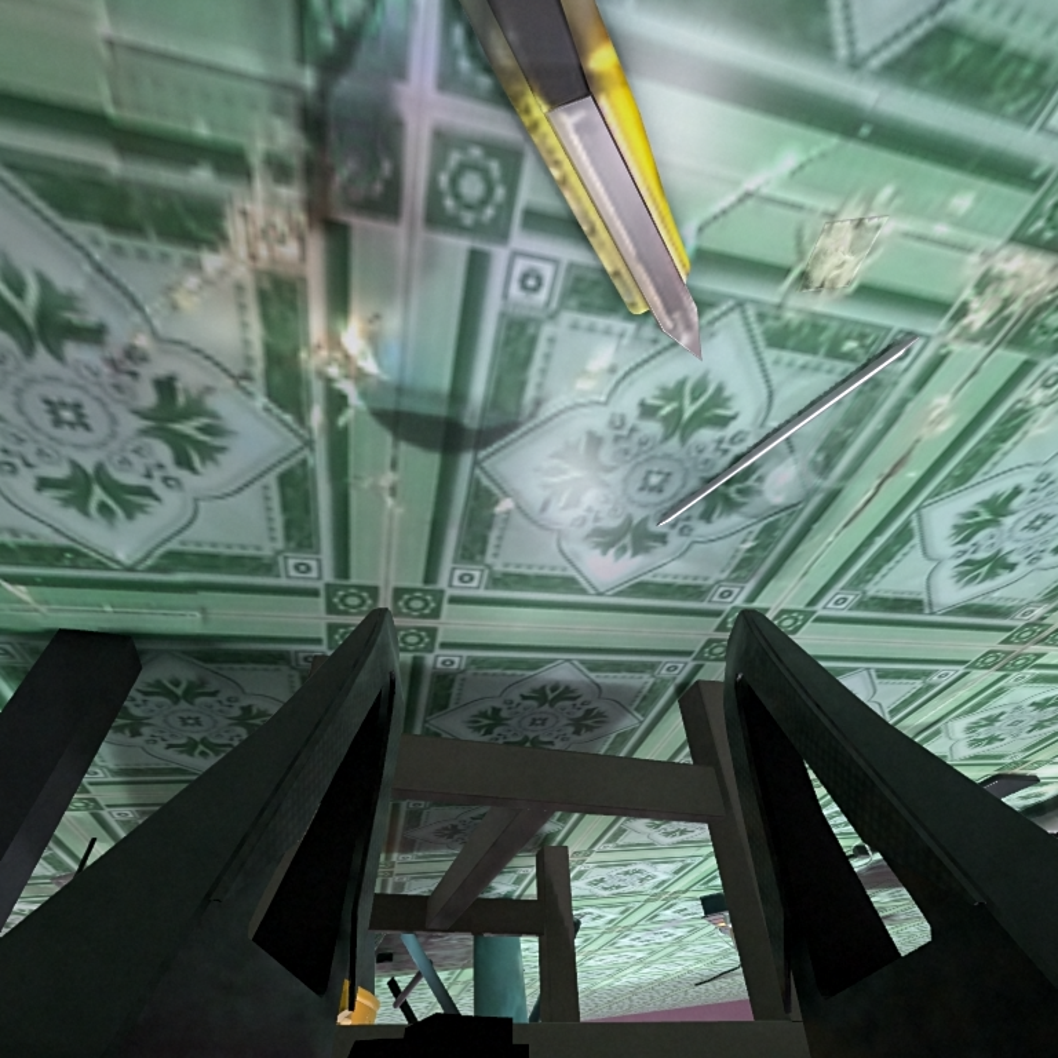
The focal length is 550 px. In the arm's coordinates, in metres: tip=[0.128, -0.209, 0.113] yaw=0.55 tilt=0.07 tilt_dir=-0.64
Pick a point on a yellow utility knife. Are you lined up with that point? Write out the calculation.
Yellow utility knife: pixel (553, 68)
Where the gripper would land: (532, 290)
Gap right in the picture ≈ 0.006 m
Gap up in the picture ≈ 0.076 m
Picture right, in the arm's axes = (cos(yaw), sin(yaw)) = (cos(0.55), sin(0.55)) = (0.853, 0.523)
Picture up, in the arm's axes = (-sin(yaw), cos(yaw)) = (-0.523, 0.853)
Move = gap right · picture right + gap up · picture up = 0.006 · (0.853, 0.523) + 0.076 · (-0.523, 0.853) = (-0.035, 0.068) m
New position = tip + move = (0.128, -0.209) + (-0.035, 0.068) = (0.093, -0.141) m
Distance to move = √((-0.035)² + 0.068²) = 0.076 m
Lined up (within 0.02 m)? 0.076 ≥ 0.02, so no
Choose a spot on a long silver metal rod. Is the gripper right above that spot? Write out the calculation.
Long silver metal rod: pixel (818, 411)
Where the gripper would land: (532, 290)
Gap right in the picture ≈ 0.156 m
Gap up in the picture ≈ -0.067 m
Picture right, in the arm's axes = (cos(yaw), sin(yaw)) = (cos(0.55), sin(0.55)) = (0.853, 0.523)
Picture up, in the arm's axes = (-sin(yaw), cos(yaw)) = (-0.523, 0.853)
Move = gap right · picture right + gap up · picture up = 0.156 · (0.853, 0.523) + (-0.067) · (-0.523, 0.853) = (0.168, 0.024) m
New position = tip + move = (0.128, -0.209) + (0.168, 0.024) = (0.296, -0.185) m
Distance to move = √(0.168² + 0.024²) = 0.170 m
Lined up (within 0.02 m)? 0.170 ≥ 0.02, so no
